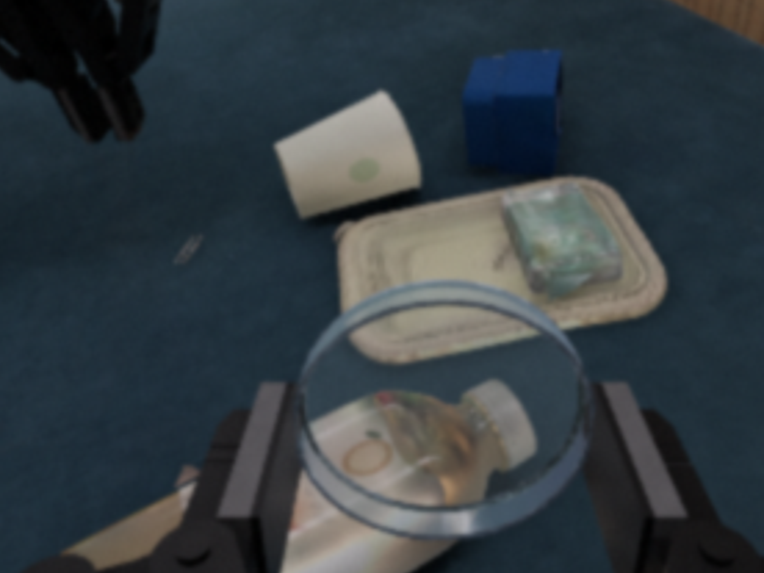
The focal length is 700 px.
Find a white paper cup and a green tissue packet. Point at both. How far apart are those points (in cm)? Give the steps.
White paper cup: at (316, 156), depth: about 44.1 cm
Green tissue packet: at (543, 233), depth: about 39.4 cm
Difference in the image plane: about 14.4 cm
Depth difference = 44.1 - 39.4 = 4.7 cm
Straight-line distance = sqrt(difference in the image plane^2 + depth difference^2) = sqrt(14.4^2 + 4.7^2) = 15.1 cm
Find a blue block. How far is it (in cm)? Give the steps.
Pixel: (496, 128)
Edge pixels: (512, 49), (512, 174)
Apparent size = 174 - 49 = 125 px
Physical size: about 8.6 cm
Distance from the camera = focal length * physical size / apparent size = 700 * 8.6 / 125 = 48.2 cm
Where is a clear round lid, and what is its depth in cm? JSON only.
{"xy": [405, 408], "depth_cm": 14.6}
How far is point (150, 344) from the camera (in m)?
0.404
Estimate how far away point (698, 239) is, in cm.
41.0
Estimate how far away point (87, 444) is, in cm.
35.6
